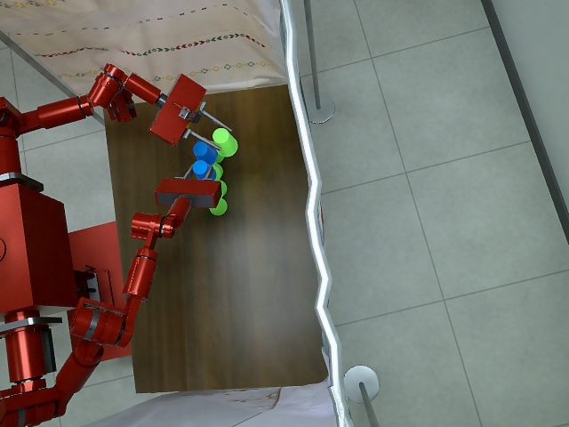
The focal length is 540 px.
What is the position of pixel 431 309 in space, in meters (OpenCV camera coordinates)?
(0.646, 0.419, 2.357)

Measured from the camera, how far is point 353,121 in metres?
2.567

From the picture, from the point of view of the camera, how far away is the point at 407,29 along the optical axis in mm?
2633

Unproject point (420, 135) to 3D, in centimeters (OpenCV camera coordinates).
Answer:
(63.6, -36.5, 251.9)

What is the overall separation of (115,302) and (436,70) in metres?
1.814

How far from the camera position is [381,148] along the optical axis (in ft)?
8.289

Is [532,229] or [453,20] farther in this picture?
[453,20]

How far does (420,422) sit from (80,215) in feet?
6.003

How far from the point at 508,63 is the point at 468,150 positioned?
44.8cm

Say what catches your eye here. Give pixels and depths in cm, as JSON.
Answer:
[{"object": "green cup", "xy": [222, 133], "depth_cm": 137.9}]

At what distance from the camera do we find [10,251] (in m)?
1.282

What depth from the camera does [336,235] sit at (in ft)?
8.092

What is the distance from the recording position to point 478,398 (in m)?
2.265

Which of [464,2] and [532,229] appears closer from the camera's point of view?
[532,229]

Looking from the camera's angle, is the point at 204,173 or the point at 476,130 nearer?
the point at 204,173

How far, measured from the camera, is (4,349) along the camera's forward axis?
252.1 centimetres

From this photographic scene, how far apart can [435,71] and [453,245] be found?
843 millimetres

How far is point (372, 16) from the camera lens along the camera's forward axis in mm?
2667
